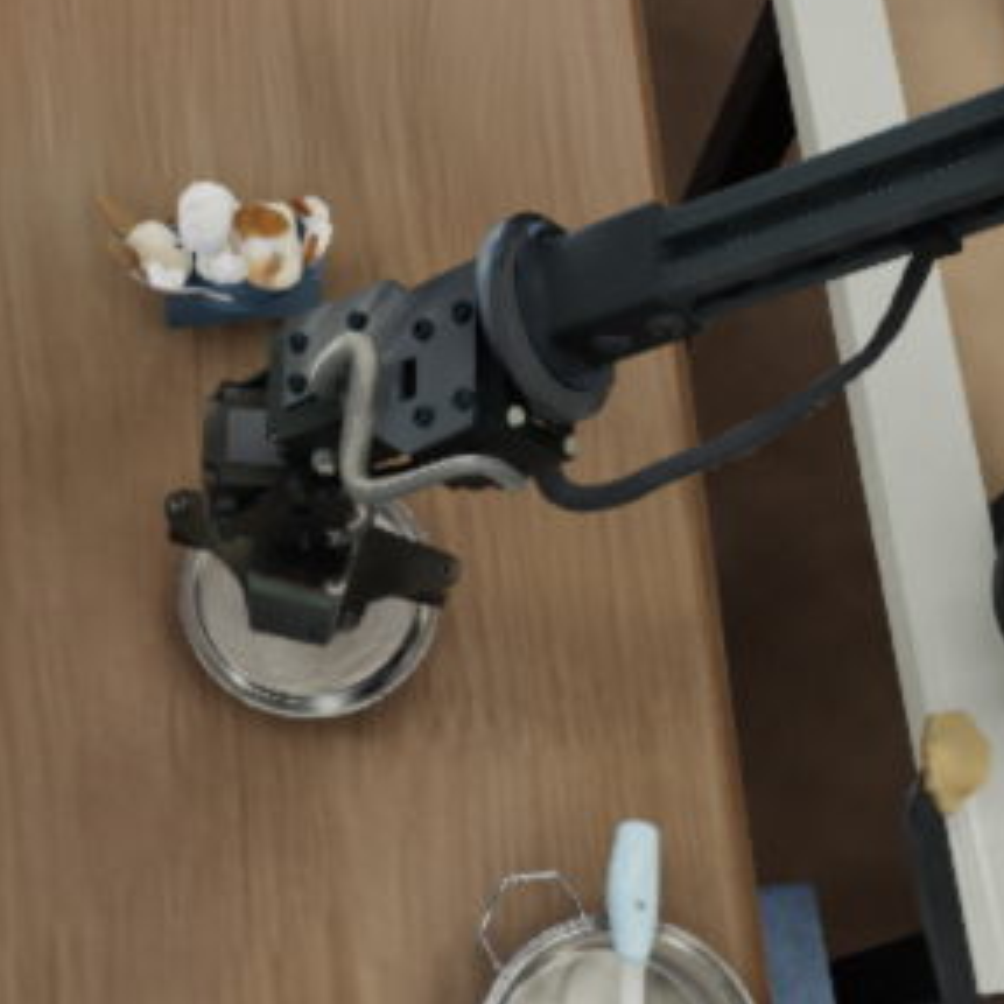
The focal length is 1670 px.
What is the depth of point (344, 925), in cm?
61.2
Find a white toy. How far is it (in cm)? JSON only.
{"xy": [274, 250], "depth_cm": 63.1}
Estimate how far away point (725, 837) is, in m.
0.63
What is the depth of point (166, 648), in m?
0.64
